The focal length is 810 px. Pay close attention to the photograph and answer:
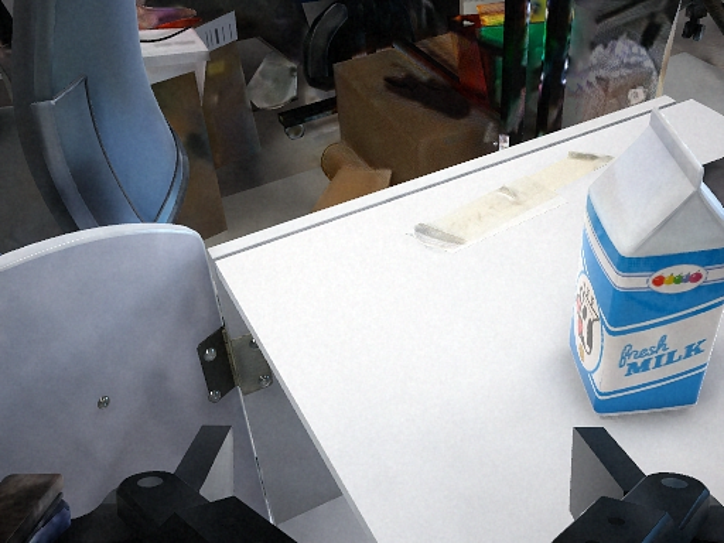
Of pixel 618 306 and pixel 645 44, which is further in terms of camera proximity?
pixel 645 44

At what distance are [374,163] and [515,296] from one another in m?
1.538

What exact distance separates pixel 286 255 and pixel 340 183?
1.501 m

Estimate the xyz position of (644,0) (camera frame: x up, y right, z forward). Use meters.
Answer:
(0.571, 0.595, 1.706)

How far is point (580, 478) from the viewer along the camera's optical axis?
18.1cm

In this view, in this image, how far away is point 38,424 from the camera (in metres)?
0.355

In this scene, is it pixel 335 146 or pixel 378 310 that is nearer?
pixel 378 310

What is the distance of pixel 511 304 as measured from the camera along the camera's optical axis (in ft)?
1.151

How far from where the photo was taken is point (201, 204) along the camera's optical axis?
1.748 meters

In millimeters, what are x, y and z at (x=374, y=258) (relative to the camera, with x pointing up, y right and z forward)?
(6, 6, 383)

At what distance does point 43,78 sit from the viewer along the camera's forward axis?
779 mm

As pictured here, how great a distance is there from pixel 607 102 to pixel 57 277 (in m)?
1.581

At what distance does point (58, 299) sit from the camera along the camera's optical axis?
34.0 cm

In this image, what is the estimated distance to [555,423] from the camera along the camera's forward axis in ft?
0.980

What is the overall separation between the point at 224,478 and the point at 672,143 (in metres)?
0.168

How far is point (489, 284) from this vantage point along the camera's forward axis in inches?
14.26

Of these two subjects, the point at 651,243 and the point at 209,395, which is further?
the point at 209,395
